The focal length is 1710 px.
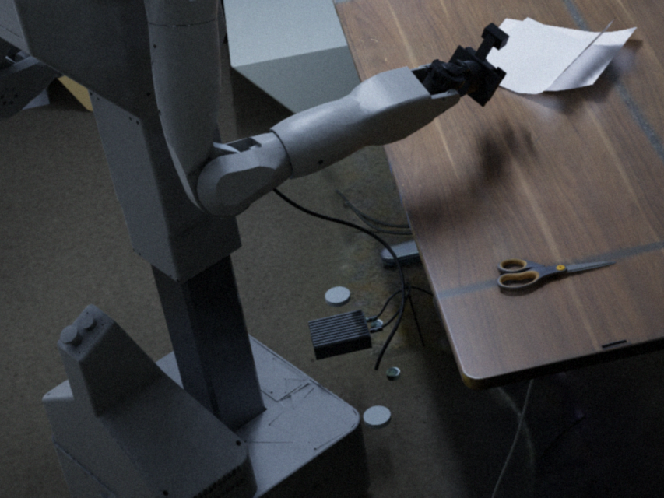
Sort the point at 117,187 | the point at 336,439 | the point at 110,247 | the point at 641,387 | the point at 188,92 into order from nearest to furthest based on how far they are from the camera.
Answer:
the point at 188,92 < the point at 117,187 < the point at 336,439 < the point at 641,387 < the point at 110,247

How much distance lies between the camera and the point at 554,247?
293.7cm

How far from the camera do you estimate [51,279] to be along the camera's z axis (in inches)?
177.77

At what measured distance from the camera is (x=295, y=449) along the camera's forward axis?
3527 mm

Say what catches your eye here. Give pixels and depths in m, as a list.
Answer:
- scissors [527,273]: 2.872 m

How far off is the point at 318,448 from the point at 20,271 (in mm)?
1361

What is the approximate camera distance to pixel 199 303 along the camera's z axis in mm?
3378

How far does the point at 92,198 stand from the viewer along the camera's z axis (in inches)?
188.31

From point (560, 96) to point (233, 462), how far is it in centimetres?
95.7

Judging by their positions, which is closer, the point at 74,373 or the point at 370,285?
the point at 74,373

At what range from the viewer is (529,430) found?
3.825 metres

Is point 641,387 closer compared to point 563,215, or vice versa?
point 563,215

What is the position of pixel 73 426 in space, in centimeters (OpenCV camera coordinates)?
(-52.6, 36.2, 349.5)

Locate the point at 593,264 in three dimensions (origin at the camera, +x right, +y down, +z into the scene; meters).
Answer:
(0.440, 0.026, 2.879)

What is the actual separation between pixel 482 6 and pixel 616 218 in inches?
31.37

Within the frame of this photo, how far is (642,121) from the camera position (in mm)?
3192

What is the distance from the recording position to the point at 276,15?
15.941 ft

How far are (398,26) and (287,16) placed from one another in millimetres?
1296
